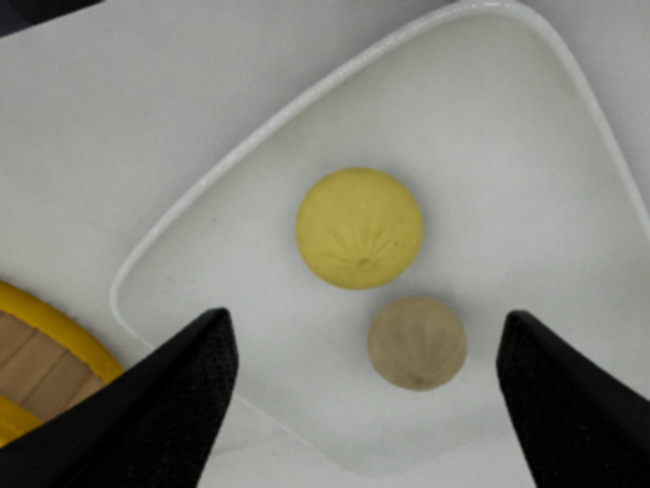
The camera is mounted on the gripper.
I'd like to know which is nearer the camera: the yellow steamed bun at 364,234 or the point at 214,429.
Answer:
the point at 214,429
I'd like to know which is nearer the camera: the point at 117,424 or the point at 105,63.
Answer:
the point at 117,424
I'd like to know which is nearer the camera: the point at 358,258 or the point at 161,275.
Answer:
the point at 358,258
Estimate depth: the point at 77,78. No need to be exact. Don't use digits.
Answer:
sixteen centimetres
What's the distance to the point at 429,268 from the camera position? No need to be exact. Don't use digits.
Answer:
nineteen centimetres
